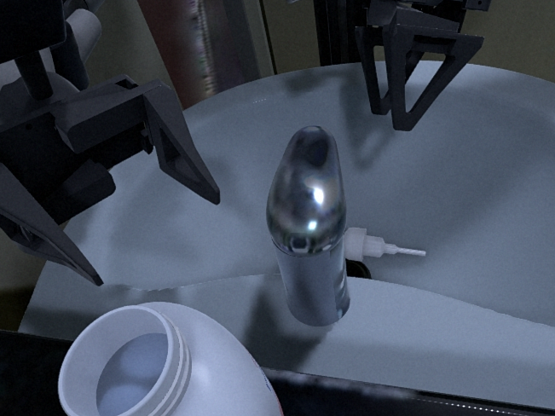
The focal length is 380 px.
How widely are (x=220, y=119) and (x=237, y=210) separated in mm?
126

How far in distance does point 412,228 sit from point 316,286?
0.292 m

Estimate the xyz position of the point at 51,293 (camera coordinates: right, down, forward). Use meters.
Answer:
(-0.214, 0.081, 0.353)

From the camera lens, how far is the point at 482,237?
440 millimetres

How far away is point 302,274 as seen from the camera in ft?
0.791

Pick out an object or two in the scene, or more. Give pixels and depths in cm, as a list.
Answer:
- chrome tap (309, 291): 25.5 cm
- white pump (355, 239): 46.9 cm

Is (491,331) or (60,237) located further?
(491,331)

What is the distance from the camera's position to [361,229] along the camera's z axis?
18.83 inches

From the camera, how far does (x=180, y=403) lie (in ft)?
0.362

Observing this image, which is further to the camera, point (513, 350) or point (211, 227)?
point (211, 227)

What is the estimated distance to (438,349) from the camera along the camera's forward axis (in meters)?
0.264

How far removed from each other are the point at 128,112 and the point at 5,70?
8.7 centimetres

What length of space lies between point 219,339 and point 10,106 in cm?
21.6

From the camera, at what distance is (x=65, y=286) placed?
1.169ft

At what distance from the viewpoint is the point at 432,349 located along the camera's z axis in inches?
10.41

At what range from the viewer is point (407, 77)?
0.359 meters

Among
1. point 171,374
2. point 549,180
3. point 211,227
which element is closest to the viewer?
point 171,374

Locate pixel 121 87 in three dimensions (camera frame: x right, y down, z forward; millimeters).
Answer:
(-101, -78, 247)
